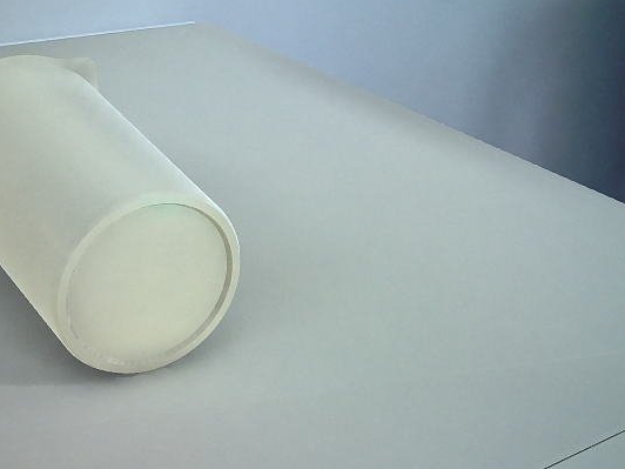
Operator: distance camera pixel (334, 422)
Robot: 31.8 cm
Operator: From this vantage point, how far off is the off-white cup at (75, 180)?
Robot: 31.8 cm
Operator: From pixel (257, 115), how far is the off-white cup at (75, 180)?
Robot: 23.3 cm
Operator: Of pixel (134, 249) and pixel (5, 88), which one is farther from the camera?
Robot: pixel (5, 88)
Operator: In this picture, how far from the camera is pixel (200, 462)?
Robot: 29.7 cm
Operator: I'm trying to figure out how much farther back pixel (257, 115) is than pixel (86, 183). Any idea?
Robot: 22.9 cm
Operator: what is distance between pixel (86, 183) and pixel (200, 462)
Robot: 8.1 cm
